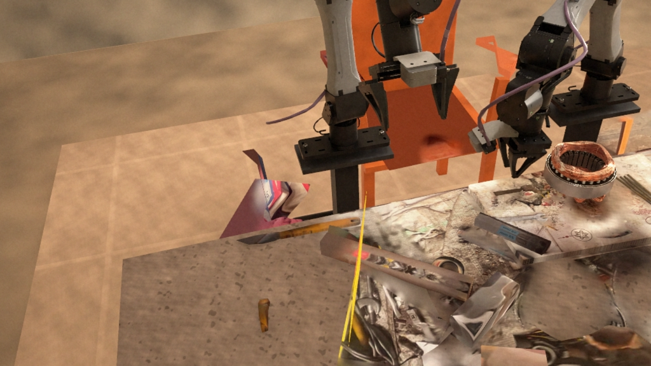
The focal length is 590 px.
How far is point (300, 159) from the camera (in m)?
1.326
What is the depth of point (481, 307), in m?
0.941
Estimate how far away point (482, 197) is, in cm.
119.6
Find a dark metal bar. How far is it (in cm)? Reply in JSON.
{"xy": [486, 220], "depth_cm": 111.5}
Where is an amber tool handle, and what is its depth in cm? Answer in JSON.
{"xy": [263, 316], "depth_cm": 99.9}
